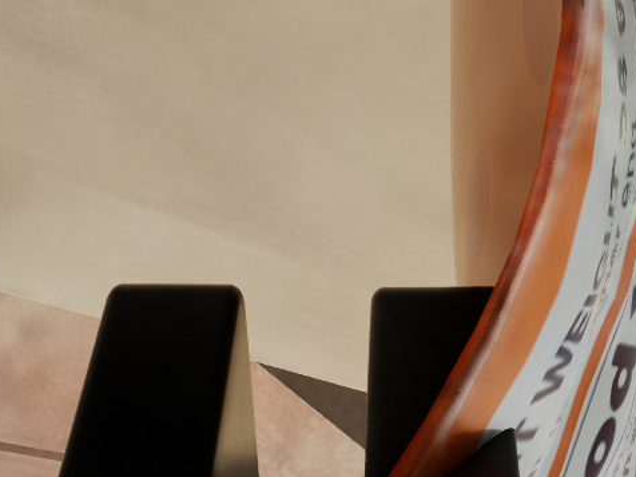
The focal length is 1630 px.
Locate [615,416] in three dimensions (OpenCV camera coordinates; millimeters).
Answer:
(17, 10, 93)

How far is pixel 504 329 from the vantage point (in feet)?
0.235

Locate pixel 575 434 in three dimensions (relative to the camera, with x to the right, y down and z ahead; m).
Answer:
(0.014, 0.011, 0.091)

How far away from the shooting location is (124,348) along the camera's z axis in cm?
8.3

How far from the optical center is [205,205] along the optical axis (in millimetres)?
339

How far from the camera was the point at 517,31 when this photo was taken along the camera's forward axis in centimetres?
8.6

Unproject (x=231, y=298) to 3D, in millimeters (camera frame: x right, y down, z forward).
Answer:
(-5, 3, 86)

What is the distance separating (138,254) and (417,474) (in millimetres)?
270

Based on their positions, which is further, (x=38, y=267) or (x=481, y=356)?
(x=38, y=267)

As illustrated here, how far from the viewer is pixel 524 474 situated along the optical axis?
0.268ft

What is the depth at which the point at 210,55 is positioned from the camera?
32.2 centimetres

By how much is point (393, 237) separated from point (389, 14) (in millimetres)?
58

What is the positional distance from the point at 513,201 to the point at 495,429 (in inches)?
0.61

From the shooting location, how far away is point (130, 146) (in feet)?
1.049

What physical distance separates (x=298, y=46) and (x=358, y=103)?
0.025 meters

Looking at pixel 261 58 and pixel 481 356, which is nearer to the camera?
pixel 481 356

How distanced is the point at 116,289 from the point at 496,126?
0.075 feet

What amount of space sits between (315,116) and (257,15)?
32 millimetres

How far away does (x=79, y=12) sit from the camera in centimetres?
29.8

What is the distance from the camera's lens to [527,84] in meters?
0.085
